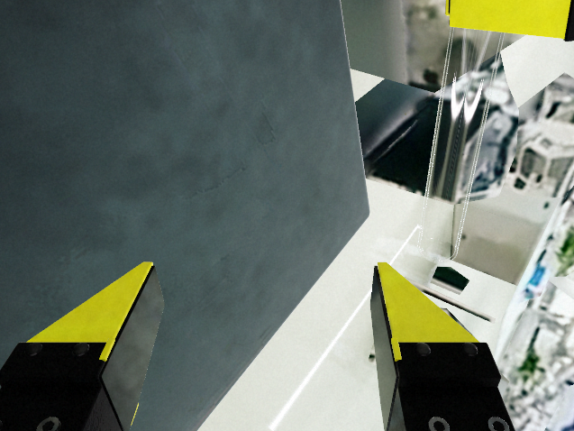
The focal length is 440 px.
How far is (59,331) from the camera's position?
0.368 ft

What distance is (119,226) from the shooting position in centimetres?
31.4

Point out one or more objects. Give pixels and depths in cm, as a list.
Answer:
- clear test tube (472, 98): 17.2 cm

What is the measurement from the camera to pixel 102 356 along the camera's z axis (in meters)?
0.104

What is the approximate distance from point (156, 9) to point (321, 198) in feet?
0.930

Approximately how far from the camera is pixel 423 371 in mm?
97

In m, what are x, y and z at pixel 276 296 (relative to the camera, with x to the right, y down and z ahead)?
(-0.012, 0.092, 0.503)

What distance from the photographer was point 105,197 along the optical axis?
0.298m

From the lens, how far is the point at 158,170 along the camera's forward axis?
1.060 feet

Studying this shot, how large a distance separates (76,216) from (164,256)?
0.084m

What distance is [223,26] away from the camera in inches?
12.80

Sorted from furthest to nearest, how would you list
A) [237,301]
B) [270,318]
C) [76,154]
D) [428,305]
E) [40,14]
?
[270,318], [237,301], [76,154], [40,14], [428,305]

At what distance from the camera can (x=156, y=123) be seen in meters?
0.309

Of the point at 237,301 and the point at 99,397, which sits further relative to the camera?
the point at 237,301

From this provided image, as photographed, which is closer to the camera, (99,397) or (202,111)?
(99,397)

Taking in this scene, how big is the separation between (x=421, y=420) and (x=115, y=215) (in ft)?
0.869

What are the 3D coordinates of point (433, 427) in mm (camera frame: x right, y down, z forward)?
(30, 43, 89)

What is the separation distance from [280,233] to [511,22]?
0.348 meters
